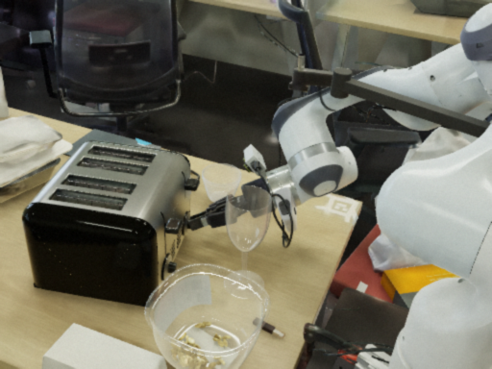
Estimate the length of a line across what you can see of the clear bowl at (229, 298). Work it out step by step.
Real size ~ 18.4 cm
Edges: (152, 293), (254, 344)
Apparent size = sqrt((254 - 152)**2 + (344 - 293)**2) = 114 px
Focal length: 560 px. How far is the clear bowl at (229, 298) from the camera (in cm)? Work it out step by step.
Distance from the camera = focal length * real size / apparent size = 560 * 18.4 / 114 = 90.4 cm
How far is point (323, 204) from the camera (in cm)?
134.8
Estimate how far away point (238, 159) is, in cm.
296.4
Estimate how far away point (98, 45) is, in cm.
237.6
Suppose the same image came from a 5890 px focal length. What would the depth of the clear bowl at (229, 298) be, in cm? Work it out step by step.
Distance from the camera = focal length * real size / apparent size = 5890 * 18.4 / 114 = 950.7 cm
